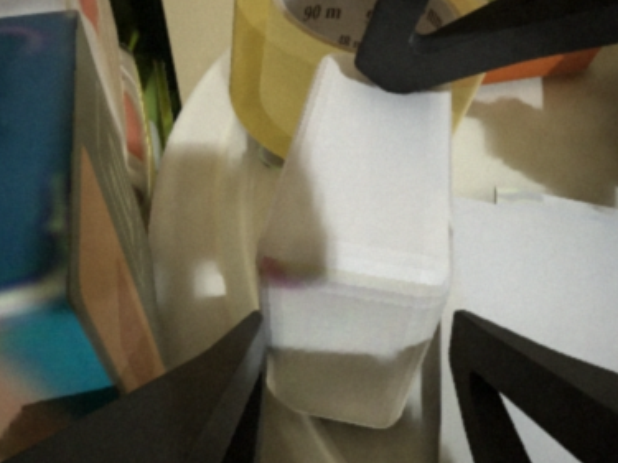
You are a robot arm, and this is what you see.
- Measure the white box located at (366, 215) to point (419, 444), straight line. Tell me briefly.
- Roughly 7.9 cm in a straight line.
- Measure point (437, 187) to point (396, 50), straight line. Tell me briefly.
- Roughly 3.5 cm in a straight line.
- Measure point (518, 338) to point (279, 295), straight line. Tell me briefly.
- Roughly 4.5 cm in a straight line.
